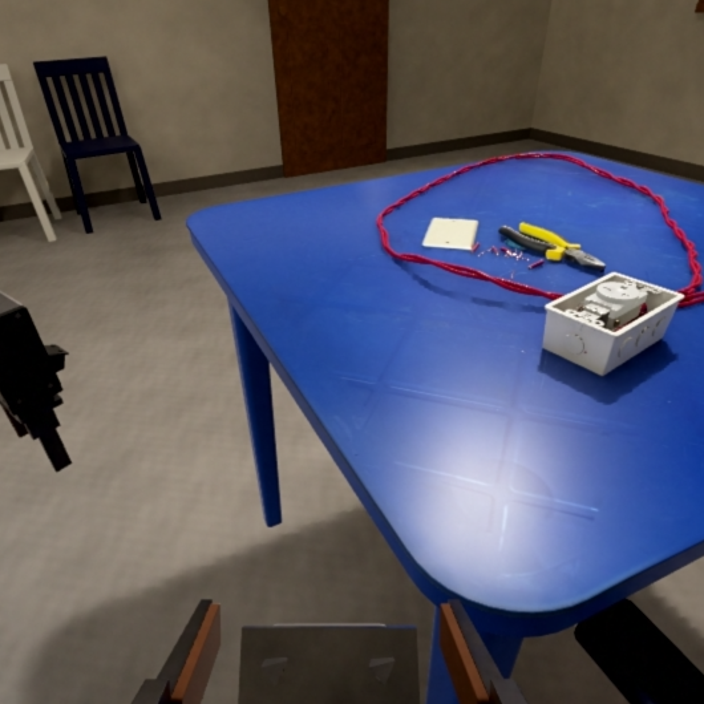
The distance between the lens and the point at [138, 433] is 61 inches.
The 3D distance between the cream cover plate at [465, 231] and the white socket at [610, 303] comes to 13 inches.
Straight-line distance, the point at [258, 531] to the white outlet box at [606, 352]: 39 inches.
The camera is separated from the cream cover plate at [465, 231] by 30 inches.
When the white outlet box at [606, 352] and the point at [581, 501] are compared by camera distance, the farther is the white outlet box at [606, 352].
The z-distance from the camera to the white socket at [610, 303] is 19 inches.
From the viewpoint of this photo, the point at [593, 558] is 12 inches away.
